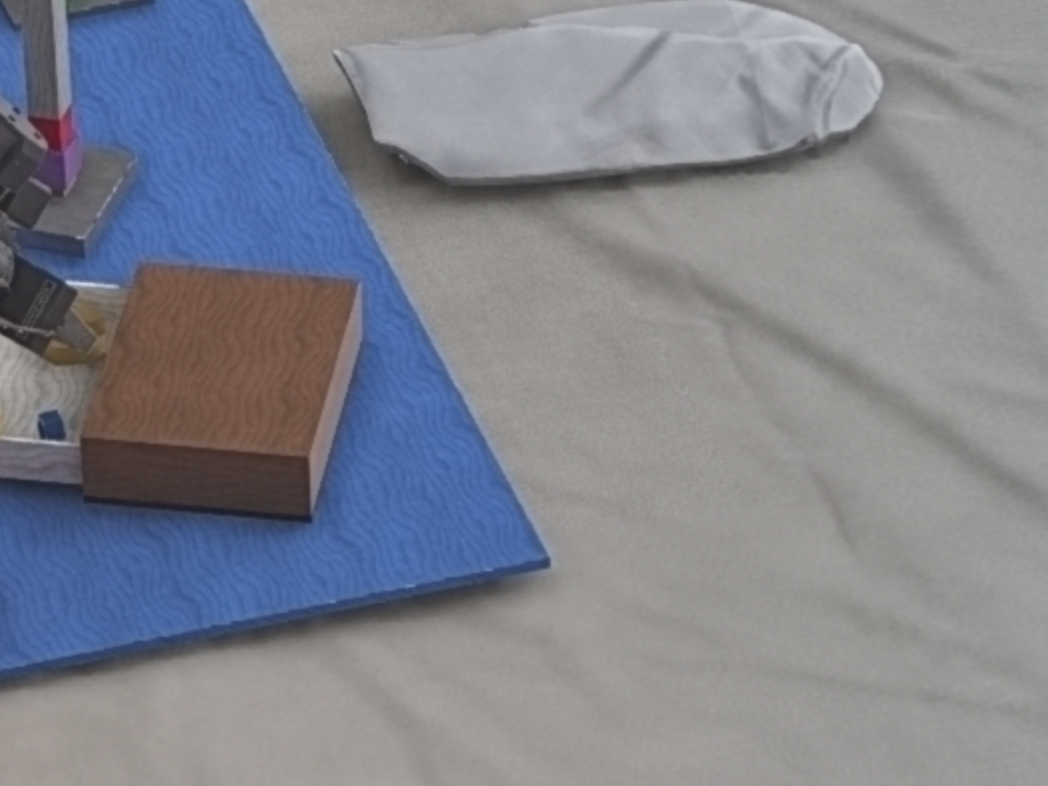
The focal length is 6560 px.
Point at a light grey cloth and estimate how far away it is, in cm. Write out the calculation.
Location: (706, 94)
Edges: (366, 115), (874, 65)
Size in the image = √((874 - 366)² + (115 - 65)²) = 510 px
Real size ≈ 33.6 cm
Distance from the camera = focal length × real size / size in the image = 6560 × 33.6 / 510 = 432.2 cm
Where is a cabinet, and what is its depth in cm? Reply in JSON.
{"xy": [162, 424], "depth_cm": 395.2}
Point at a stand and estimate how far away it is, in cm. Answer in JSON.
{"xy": [82, 199], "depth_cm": 421.9}
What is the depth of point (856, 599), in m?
3.882
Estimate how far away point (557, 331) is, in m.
4.125
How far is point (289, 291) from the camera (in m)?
4.059
